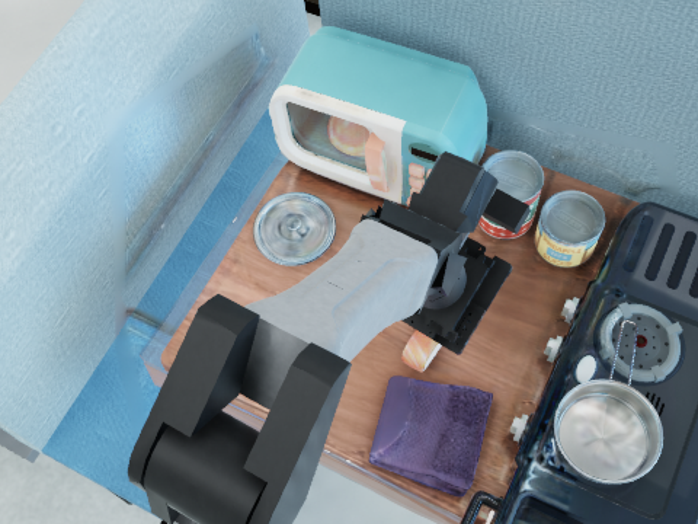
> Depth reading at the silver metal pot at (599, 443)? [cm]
85.1 centimeters
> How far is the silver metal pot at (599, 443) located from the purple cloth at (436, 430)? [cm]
15.8 centimeters
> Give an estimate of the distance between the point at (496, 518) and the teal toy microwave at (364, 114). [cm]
41.7 centimeters
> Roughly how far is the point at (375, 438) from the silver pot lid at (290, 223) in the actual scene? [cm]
26.8 centimeters
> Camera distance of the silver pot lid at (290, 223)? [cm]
102.1 centimeters
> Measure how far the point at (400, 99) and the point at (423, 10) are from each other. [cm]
9.8 centimeters
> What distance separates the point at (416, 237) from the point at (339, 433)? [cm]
32.7 centimeters
